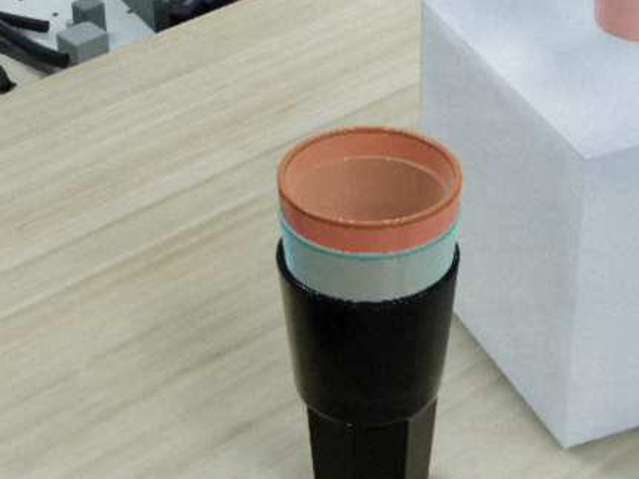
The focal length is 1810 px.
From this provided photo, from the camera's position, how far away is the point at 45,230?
1.012 metres

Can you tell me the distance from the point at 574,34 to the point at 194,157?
0.298m

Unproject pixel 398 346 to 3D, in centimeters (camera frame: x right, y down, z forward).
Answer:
(3.2, 4.4, 74.6)

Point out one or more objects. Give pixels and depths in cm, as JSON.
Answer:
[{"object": "light cyan cup", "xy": [353, 283], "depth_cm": 72.6}, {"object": "orange cup", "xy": [344, 190], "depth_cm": 78.0}, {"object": "black cup", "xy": [338, 346], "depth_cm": 74.6}]

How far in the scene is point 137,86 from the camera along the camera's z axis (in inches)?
45.01

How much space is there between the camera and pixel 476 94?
0.850m

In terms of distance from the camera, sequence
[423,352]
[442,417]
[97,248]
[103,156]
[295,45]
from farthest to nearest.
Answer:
[295,45]
[103,156]
[97,248]
[442,417]
[423,352]

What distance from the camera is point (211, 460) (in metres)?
0.853

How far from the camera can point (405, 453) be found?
2.593 feet

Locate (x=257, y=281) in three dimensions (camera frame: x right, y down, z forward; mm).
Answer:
(-33, 22, 970)

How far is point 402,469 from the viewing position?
2.612 feet

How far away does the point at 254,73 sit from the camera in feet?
3.790

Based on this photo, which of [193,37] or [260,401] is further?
[193,37]

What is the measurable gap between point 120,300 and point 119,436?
0.358 ft

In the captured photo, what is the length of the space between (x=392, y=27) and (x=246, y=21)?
9.8cm

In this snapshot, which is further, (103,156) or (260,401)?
(103,156)

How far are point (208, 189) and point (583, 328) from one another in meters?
0.301

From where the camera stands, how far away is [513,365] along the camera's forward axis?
88.5 cm
